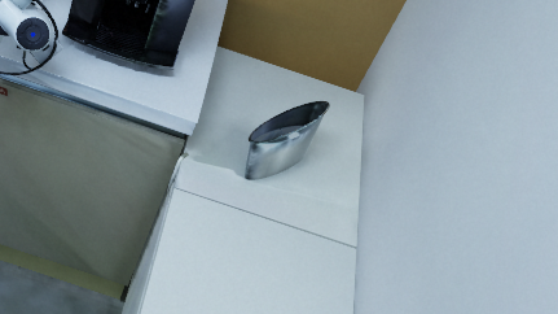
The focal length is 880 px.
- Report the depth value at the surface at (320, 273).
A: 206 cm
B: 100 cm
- A
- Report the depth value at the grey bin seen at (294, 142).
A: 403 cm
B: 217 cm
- B
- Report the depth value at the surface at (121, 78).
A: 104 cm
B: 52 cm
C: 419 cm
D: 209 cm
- D
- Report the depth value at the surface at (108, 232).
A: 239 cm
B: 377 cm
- A
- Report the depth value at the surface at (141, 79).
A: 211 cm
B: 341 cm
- A
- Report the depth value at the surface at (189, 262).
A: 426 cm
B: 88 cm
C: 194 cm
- C
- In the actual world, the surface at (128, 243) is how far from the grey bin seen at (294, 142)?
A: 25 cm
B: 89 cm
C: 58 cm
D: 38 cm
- C
